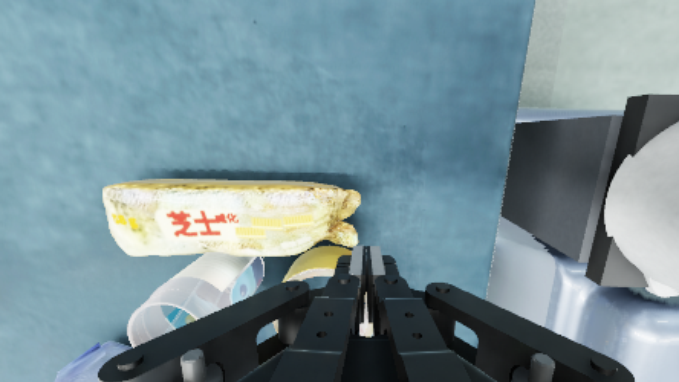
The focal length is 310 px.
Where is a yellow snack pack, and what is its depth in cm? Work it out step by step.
Position in the image: (227, 211)
Endpoints: (107, 217), (347, 217)
Span in pixels = 347 - 107 = 240 px
True span ≈ 18.9 cm
Depth = focal length × true span / span in pixels = 310 × 18.9 / 240 = 24.4 cm
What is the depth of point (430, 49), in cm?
25.3
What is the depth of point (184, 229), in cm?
24.1
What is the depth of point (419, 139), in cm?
27.2
